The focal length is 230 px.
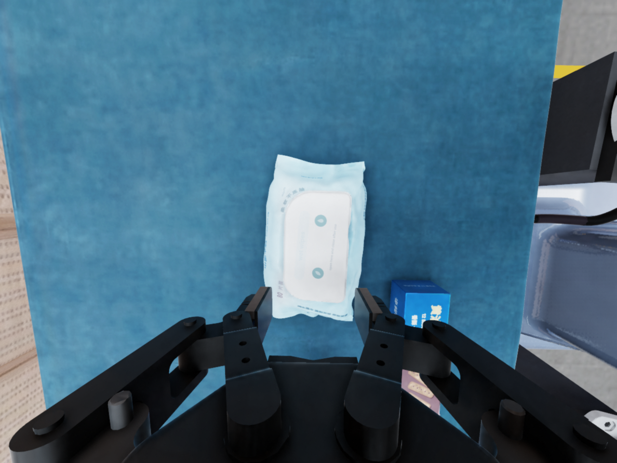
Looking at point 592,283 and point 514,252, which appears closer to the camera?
point 514,252

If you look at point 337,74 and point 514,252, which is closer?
point 337,74

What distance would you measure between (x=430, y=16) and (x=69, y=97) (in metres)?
0.466

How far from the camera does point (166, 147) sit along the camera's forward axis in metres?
0.310

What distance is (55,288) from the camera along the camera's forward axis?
340 millimetres

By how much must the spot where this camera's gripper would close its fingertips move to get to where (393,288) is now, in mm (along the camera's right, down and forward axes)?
(113, 32, 171)

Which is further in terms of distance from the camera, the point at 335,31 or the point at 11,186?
the point at 11,186

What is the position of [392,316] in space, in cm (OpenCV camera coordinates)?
(3.8, 3.8, 10.5)

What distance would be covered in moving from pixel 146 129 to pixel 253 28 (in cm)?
18.7

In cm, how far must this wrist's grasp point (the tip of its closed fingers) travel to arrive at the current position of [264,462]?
10.1

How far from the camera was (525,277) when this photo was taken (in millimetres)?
322

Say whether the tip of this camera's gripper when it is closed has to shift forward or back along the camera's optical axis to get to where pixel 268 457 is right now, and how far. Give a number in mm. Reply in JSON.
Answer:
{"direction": "back", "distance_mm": 100}

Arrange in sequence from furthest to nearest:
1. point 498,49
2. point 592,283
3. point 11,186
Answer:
point 592,283
point 11,186
point 498,49

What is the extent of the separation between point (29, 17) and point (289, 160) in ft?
1.236

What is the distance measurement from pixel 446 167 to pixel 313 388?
0.323m

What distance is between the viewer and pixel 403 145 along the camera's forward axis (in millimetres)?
303

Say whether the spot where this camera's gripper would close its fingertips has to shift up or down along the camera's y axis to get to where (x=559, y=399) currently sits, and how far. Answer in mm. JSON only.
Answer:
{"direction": "down", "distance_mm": 230}

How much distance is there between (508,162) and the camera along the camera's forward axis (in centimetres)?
30.3

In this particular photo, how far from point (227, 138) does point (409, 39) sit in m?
0.257

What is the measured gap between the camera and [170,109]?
0.995ft

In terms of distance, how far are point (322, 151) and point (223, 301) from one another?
251 mm

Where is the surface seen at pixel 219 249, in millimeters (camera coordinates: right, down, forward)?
(-124, 25, 327)

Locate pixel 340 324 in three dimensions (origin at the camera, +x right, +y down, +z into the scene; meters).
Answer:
(0.046, 0.134, 0.337)

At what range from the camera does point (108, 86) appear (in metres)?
0.301

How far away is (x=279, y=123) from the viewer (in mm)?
303

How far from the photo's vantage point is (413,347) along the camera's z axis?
9.8 centimetres

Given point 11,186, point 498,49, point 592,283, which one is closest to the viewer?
point 498,49
